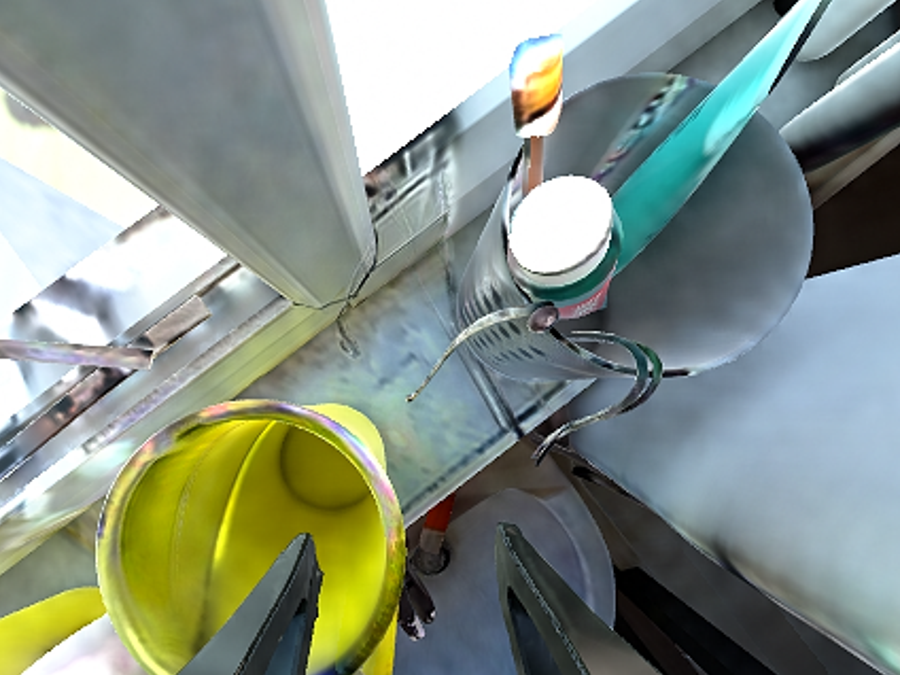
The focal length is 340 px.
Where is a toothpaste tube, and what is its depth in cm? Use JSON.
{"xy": [546, 223], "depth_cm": 9.8}
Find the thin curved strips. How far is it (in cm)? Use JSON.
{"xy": [637, 349], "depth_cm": 12.1}
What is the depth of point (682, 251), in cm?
18.2
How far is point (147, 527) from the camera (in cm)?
13.4
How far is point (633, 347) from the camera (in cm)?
12.3
